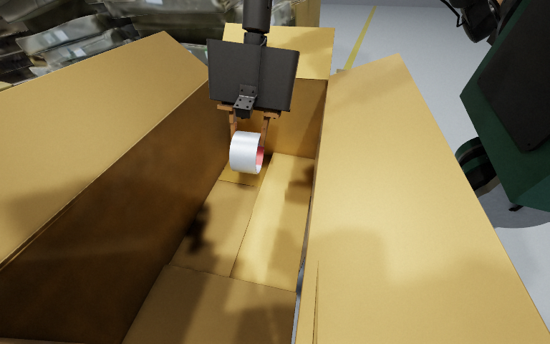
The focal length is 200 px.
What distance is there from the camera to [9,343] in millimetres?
179

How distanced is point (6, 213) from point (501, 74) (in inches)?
26.85

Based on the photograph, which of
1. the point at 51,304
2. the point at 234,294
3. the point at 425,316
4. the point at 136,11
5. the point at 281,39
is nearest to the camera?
the point at 425,316

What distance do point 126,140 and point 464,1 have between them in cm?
74.6

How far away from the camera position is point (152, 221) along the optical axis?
14.35 inches

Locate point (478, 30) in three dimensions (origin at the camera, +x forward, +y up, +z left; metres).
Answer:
(0.509, 0.358, -0.516)

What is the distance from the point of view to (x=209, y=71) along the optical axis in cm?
32.1

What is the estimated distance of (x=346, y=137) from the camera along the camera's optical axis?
284mm

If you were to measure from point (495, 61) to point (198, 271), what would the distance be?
67.7 cm

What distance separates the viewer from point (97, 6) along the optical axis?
1.269 m

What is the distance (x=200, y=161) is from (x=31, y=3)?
181.8 cm

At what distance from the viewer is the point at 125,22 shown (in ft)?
4.595

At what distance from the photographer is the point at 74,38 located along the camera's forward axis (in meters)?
1.358

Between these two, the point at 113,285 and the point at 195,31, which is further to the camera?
the point at 195,31

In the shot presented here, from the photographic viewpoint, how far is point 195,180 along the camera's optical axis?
48.2 centimetres

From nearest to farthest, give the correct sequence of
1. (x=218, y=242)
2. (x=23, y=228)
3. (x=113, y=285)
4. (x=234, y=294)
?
(x=23, y=228)
(x=113, y=285)
(x=234, y=294)
(x=218, y=242)

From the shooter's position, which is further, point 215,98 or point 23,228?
point 215,98

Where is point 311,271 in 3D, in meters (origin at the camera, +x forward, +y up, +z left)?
(0.177, -0.087, -0.032)

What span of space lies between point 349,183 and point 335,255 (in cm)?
8.5

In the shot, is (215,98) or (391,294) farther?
(215,98)

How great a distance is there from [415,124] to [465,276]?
18.0 centimetres

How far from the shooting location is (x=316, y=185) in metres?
0.245

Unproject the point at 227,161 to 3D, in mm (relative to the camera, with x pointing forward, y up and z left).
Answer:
(649, 34, 154)
